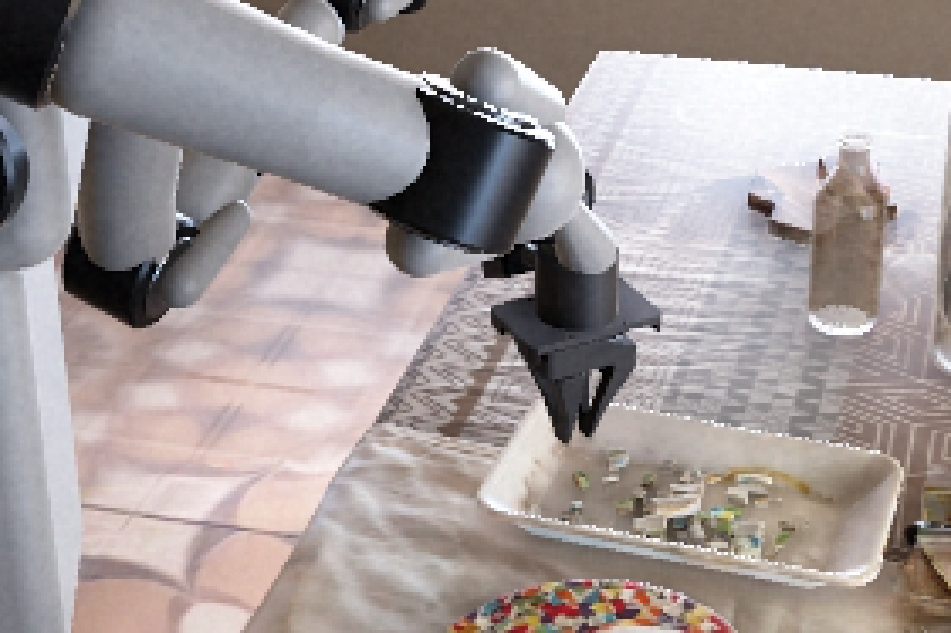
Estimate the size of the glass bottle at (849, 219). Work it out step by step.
True span ≈ 15.6 cm
Opposite edges: (840, 334), (855, 149)
Span in pixels = √((855 − 840)² + (334 − 149)²) = 186 px
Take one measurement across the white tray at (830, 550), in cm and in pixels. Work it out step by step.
True span ≈ 27.3 cm
Opposite edges: (499, 457), (889, 527)
Span in pixels = √((889 − 499)² + (527 − 457)²) = 396 px
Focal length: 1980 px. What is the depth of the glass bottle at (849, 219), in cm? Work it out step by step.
Distance from the camera = focal length × true span / span in pixels = 1980 × 15.6 / 186 = 166.1 cm
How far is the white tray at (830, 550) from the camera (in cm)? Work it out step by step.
Distance from the camera = focal length × true span / span in pixels = 1980 × 27.3 / 396 = 136.5 cm
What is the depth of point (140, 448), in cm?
290.7
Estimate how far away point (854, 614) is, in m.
1.280
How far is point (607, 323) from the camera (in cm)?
132.9
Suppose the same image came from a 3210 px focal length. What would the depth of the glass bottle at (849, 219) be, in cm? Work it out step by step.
Distance from the camera = focal length × true span / span in pixels = 3210 × 15.6 / 186 = 269.2 cm
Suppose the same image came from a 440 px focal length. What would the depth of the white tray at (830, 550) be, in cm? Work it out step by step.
Distance from the camera = focal length × true span / span in pixels = 440 × 27.3 / 396 = 30.3 cm
